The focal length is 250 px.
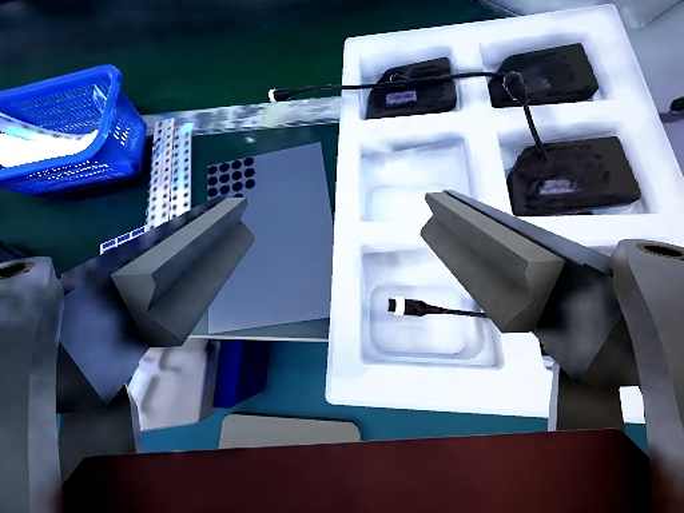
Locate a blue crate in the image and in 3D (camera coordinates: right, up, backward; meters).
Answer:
[237,378], at (-0.273, -0.318, -0.644)

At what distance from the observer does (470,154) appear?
28.4cm

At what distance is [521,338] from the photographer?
223mm

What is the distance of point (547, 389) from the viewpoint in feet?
0.688

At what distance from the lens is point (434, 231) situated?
0.100 metres

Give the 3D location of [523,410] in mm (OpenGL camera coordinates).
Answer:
(152, -129, -208)

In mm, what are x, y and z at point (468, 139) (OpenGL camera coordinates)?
(148, 137, -290)

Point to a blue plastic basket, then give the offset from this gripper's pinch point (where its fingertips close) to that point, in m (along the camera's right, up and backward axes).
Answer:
(110, 151), offset (-0.333, 0.129, -0.240)

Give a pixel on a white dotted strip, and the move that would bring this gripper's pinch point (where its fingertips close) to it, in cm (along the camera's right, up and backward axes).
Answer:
(178, 190), offset (-25.9, 8.3, -27.7)

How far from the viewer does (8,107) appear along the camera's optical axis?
16.05 inches

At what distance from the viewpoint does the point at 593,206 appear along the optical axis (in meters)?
0.256

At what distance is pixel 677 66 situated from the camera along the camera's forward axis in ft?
1.042

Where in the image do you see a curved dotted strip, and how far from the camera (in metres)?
[26, 127], 0.422 metres

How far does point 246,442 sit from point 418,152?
2.917 ft

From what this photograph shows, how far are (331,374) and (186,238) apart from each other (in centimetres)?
20.9

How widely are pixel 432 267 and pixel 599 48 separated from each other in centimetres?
34.8

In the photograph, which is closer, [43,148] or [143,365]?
[43,148]

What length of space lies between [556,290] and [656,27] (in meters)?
0.578

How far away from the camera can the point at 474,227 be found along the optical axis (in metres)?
0.068

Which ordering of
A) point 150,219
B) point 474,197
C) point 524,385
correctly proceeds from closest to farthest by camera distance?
point 524,385, point 474,197, point 150,219

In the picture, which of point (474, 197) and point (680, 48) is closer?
point (474, 197)
